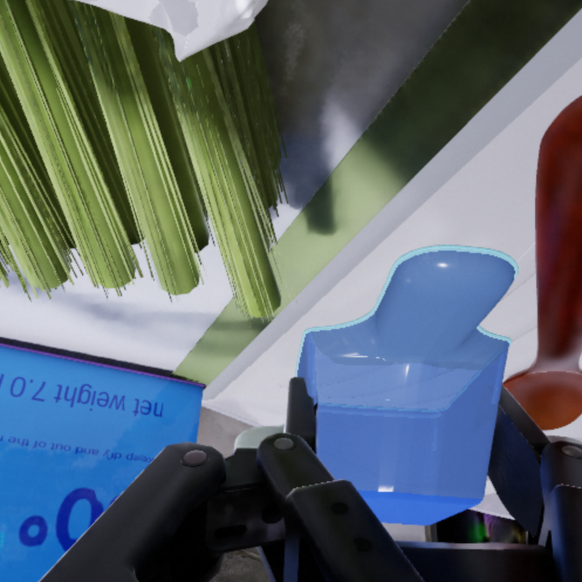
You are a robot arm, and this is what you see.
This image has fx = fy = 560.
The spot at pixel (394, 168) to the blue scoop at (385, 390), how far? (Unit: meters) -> 0.06 meters
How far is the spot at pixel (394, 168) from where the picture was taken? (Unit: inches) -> 4 inches
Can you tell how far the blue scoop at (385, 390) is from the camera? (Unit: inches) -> 6 inches
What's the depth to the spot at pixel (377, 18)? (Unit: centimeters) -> 9 centimeters
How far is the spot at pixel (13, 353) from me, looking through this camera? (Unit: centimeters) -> 19 centimeters
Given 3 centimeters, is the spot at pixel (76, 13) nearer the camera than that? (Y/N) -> N
